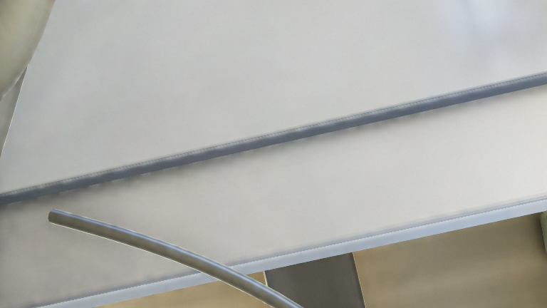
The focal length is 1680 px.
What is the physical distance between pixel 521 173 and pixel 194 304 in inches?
33.91

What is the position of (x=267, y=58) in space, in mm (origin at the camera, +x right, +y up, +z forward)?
(-2, 30, 530)

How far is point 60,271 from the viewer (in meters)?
0.524

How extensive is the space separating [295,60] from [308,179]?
1.50 inches

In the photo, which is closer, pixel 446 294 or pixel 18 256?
pixel 18 256

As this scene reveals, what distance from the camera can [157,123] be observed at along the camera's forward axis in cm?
52.3

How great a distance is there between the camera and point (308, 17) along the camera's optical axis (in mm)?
534

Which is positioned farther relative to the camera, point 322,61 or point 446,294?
point 446,294

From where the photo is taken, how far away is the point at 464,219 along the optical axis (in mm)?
538

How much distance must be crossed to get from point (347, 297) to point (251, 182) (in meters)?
0.759

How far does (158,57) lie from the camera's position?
52.9cm

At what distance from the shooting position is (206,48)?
530 millimetres

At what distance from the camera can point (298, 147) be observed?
0.536 m

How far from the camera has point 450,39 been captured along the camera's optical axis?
532 millimetres

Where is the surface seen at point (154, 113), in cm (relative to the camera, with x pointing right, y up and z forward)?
(-3.7, 1.3, 52.4)

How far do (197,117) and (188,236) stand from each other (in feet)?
0.123

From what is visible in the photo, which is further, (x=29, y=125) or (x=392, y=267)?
(x=392, y=267)

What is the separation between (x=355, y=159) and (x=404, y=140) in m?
0.017

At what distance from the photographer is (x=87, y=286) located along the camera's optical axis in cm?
52.3

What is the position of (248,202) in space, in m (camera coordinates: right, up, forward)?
(-0.008, -0.015, 0.531)

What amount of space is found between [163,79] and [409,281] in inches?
34.61
